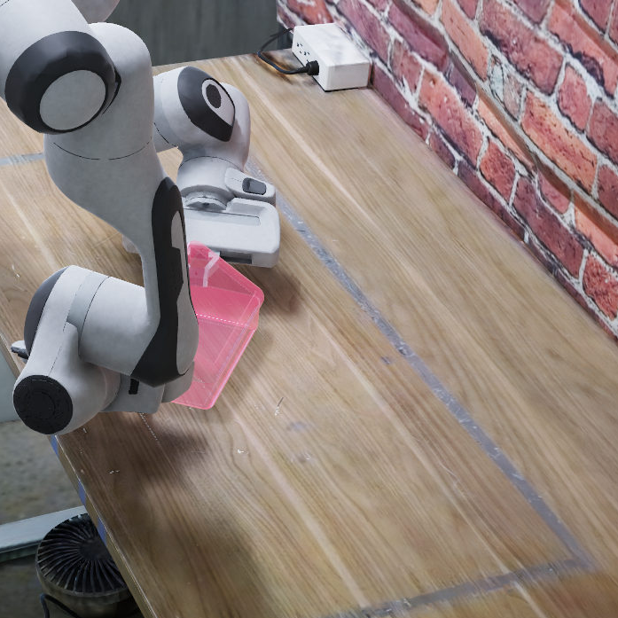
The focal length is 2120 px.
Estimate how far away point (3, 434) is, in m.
3.923
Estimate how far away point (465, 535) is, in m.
2.370
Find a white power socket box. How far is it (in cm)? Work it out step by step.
Location: (337, 62)
Opposite edges: (267, 63), (363, 54)
Apparent span = sqrt((363 - 267)^2 + (63 - 54)^2) = 96 px
True span: about 15.3 cm
Distance = focal length * true span / apparent span = 2120 * 15.3 / 96 = 337.9 cm
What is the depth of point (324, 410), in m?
2.555
